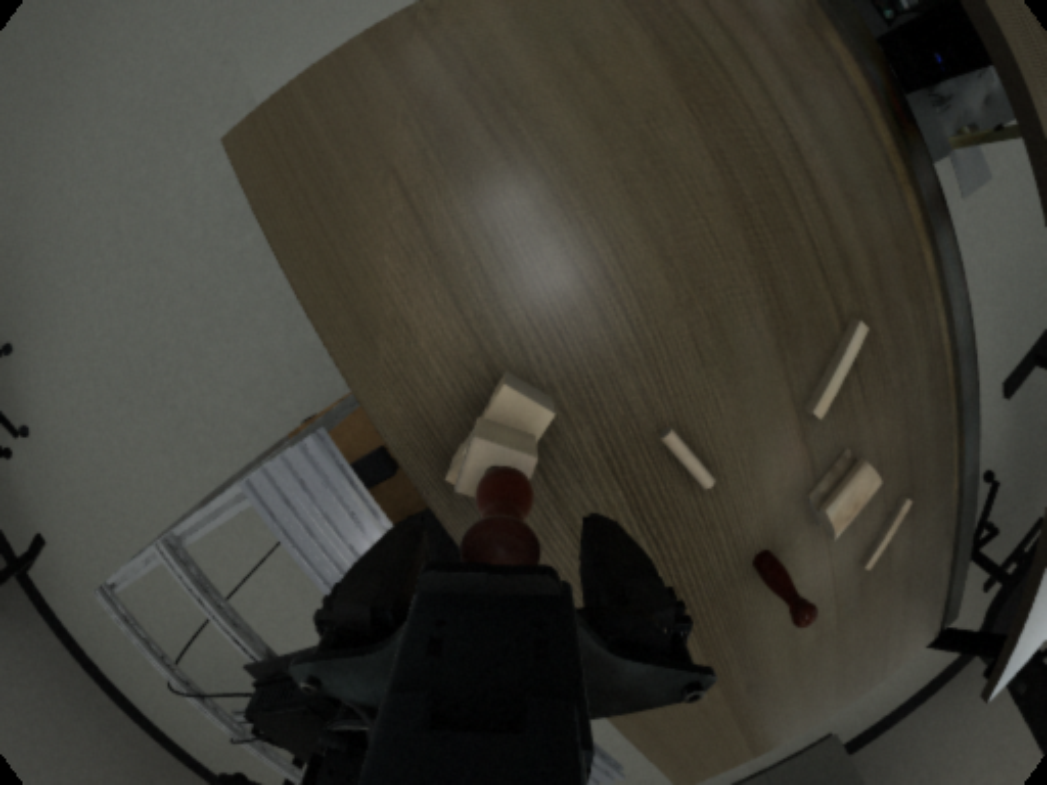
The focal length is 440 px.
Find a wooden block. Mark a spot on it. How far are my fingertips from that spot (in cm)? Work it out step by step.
Where the fingertips would meet: at (505, 544), depth ≈ 14.4 cm
Wooden block: at (514, 399), depth ≈ 20.9 cm
Forward = object depth - fingertip depth = 20.9 - 14.4 = 6.5 cm
Right of the fingertips ≈ 0.2 cm
Down from the fingertips ≈ -4.9 cm
Distance = sqrt(forward^2 + right^2 + down^2) = sqrt(6.5^2 + 0.2^2 + (-4.9)^2) = 8.1 cm
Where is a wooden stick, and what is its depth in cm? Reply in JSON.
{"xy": [890, 528], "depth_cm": 26.0}
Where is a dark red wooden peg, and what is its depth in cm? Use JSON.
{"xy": [508, 503], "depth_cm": 16.2}
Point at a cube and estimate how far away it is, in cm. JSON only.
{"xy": [497, 448], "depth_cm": 18.4}
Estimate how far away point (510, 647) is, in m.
0.059
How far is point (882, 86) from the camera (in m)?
0.182
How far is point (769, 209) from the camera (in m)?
0.211
